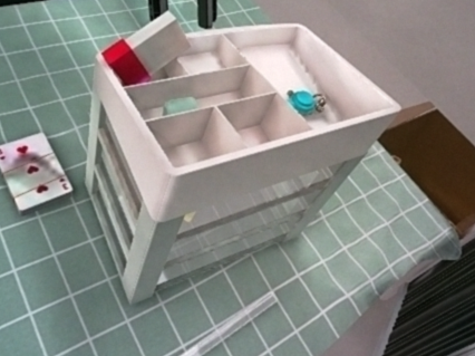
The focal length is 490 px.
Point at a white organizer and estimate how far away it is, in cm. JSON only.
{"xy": [229, 164], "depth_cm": 33.2}
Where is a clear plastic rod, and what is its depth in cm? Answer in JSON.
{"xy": [267, 301], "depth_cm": 52.3}
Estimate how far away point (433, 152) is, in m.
1.404
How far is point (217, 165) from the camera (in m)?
0.325
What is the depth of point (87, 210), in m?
0.536
